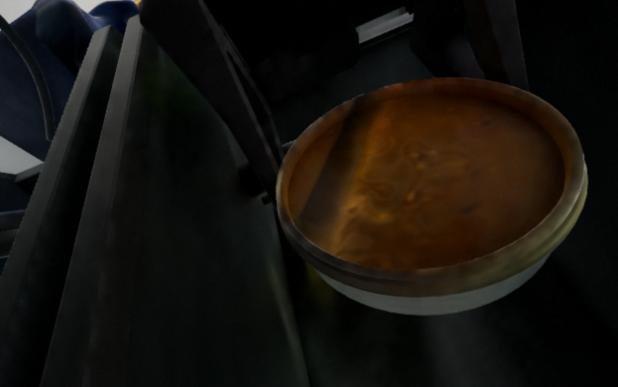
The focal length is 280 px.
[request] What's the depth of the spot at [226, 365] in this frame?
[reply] About 7.9 centimeters.
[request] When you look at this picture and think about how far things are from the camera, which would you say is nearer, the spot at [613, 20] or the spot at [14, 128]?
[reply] The spot at [613, 20] sits closer.
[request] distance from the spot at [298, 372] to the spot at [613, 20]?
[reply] About 16.5 centimeters, straight-line.
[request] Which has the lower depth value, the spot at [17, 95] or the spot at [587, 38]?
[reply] The spot at [587, 38] sits closer.
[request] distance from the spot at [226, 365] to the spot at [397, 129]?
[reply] approx 8.7 centimeters
